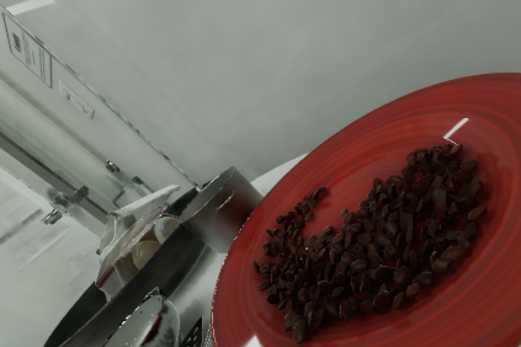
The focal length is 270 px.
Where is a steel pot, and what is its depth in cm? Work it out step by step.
Position in the image: (223, 220)
Edge pixels: (200, 238), (245, 178)
Size in pixels = √((245 - 200)² + (238 - 178)²) = 75 px
Physical size ≈ 8.5 cm
Distance = focal length × physical size / size in pixels = 270 × 8.5 / 75 = 30.6 cm
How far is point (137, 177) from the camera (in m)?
1.091
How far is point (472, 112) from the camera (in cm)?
17.6
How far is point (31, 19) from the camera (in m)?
0.645
